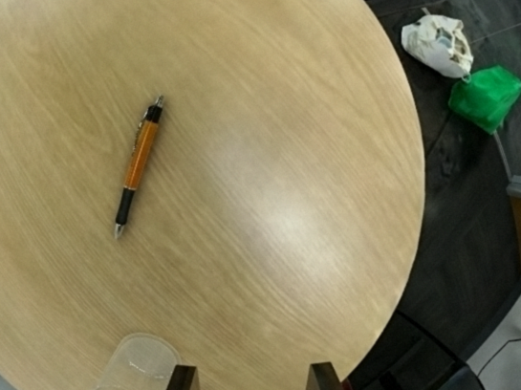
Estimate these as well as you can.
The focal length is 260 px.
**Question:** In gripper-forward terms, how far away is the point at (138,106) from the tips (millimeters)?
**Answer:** Approx. 143 mm

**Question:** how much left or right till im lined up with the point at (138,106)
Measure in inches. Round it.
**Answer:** Left by 4 in

